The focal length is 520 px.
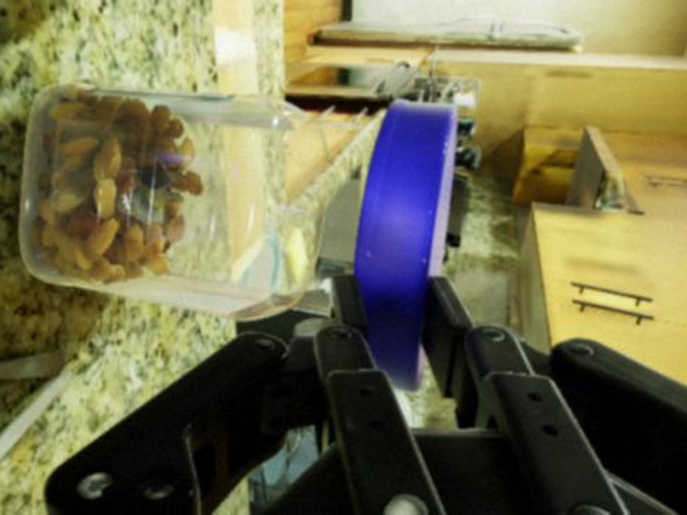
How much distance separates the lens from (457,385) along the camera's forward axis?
0.135 m

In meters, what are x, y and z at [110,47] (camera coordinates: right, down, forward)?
(-0.149, -0.135, 0.324)

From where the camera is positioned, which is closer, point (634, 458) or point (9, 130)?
point (634, 458)

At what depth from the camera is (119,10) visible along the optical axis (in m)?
0.327

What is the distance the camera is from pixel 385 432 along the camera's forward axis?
0.283 ft

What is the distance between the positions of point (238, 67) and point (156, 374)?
0.449m

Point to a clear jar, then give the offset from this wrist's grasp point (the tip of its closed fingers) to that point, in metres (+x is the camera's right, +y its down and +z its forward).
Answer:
[102, 180], offset (-0.135, -0.053, 0.081)

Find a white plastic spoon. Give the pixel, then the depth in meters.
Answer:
[19,424], 0.286 meters

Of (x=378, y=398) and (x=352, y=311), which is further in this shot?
(x=352, y=311)

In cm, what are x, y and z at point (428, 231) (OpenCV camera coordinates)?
(2.5, -0.8, 15.9)

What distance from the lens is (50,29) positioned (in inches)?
10.86

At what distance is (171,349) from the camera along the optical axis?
45.6 centimetres

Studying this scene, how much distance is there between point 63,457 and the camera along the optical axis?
0.337 metres

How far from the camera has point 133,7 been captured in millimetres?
341

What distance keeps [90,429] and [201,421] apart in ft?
1.056

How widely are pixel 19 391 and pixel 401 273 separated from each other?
0.255m

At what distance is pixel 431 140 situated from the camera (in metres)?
0.169
